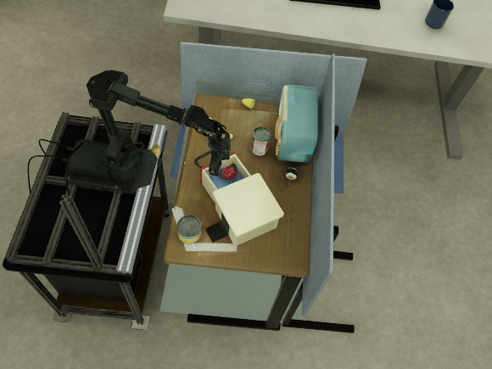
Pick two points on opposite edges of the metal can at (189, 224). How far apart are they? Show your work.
True size: about 8.3 cm
Edges: (189, 214), (189, 244)
Apparent size = 244 - 214 = 30 px
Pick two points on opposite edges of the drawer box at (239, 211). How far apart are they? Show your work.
True size: about 16.8 cm
Edges: (228, 185), (252, 238)
Apparent size = sqrt((252 - 228)^2 + (238 - 185)^2) = 58 px
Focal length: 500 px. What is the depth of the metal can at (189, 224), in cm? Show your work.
Distance = focal length * true size / apparent size = 500 * 8.3 / 30 = 138.3 cm
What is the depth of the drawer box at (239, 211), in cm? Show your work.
Distance = focal length * true size / apparent size = 500 * 16.8 / 58 = 144.8 cm
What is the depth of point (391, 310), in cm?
205.7
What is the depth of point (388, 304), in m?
2.07
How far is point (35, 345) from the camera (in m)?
1.80
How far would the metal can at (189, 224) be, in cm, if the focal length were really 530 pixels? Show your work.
Distance = focal length * true size / apparent size = 530 * 8.3 / 30 = 146.6 cm
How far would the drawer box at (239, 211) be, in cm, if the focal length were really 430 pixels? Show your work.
Distance = focal length * true size / apparent size = 430 * 16.8 / 58 = 124.6 cm
